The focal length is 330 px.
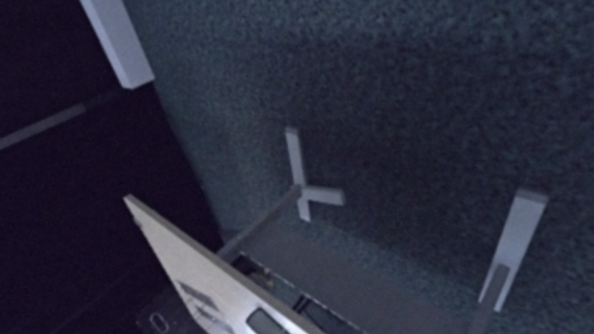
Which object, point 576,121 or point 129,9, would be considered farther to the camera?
point 129,9

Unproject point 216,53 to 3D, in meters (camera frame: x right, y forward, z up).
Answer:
(-0.332, 1.287, 0.448)

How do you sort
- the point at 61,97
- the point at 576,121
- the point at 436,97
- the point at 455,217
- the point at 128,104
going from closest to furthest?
the point at 576,121 < the point at 436,97 < the point at 455,217 < the point at 61,97 < the point at 128,104

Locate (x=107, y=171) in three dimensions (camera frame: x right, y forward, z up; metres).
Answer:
(-1.038, 1.669, -0.026)

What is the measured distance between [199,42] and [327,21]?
640 millimetres

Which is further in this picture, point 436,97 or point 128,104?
point 128,104

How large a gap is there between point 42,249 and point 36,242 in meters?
0.053

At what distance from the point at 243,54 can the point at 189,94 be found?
20.30 inches

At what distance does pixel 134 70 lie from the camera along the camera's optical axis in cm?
163.3

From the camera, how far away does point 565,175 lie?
76.5 cm

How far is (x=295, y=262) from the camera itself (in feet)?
3.538

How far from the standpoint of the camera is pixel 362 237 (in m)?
1.325

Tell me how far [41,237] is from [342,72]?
1609 mm

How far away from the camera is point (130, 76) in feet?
5.329

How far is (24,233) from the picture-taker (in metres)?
1.410

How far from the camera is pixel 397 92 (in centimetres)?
90.3

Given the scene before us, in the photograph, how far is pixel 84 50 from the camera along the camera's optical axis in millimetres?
1547

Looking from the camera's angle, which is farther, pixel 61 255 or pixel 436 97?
pixel 61 255

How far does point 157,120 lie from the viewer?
1.835 metres

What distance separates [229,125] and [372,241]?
80.7cm

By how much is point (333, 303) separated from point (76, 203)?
1410 millimetres

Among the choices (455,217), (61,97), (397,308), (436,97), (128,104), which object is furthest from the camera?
(128,104)

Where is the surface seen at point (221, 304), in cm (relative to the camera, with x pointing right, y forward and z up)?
(-17.7, 71.5, -31.3)
